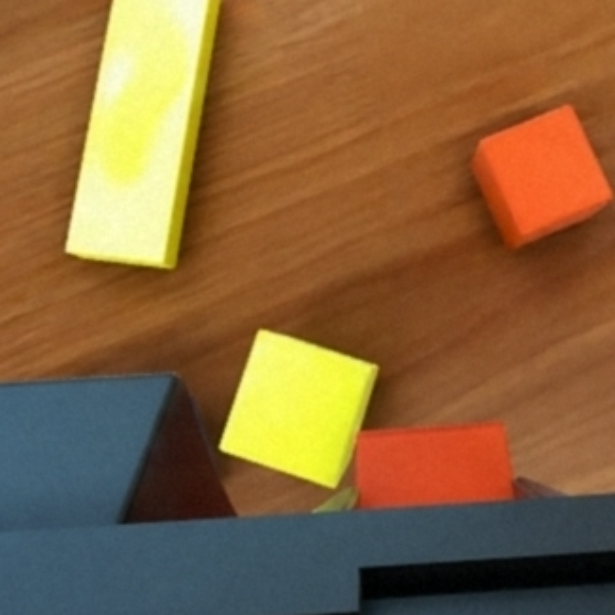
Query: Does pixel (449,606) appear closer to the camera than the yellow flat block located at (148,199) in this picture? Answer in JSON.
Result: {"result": true}
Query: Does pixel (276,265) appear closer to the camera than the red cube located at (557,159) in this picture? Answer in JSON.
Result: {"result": false}
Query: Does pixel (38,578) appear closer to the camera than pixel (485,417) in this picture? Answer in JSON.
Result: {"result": true}
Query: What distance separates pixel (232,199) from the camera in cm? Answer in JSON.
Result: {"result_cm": 26.3}
